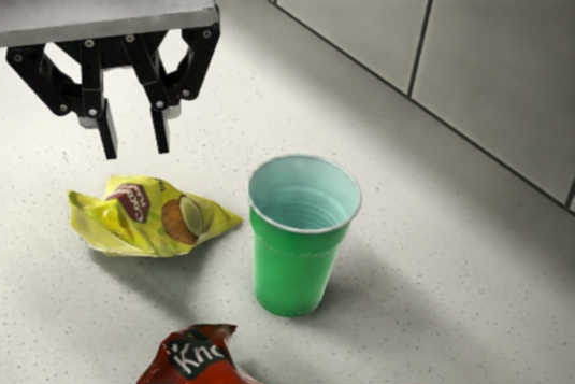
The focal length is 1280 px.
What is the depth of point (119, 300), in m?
1.082
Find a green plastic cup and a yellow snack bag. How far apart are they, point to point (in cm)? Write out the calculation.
Green plastic cup: pixel (285, 255), depth ≈ 101.2 cm
Yellow snack bag: pixel (147, 202), depth ≈ 108.2 cm
Offset in the image plane ≈ 11.8 cm
Depth offset = 108.2 - 101.2 = 7.0 cm
Total distance = √(offset in the image plane² + depth offset²) = √(11.8² + 7.0²) = 13.7 cm
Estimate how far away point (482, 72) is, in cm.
119.8
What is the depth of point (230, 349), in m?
1.049
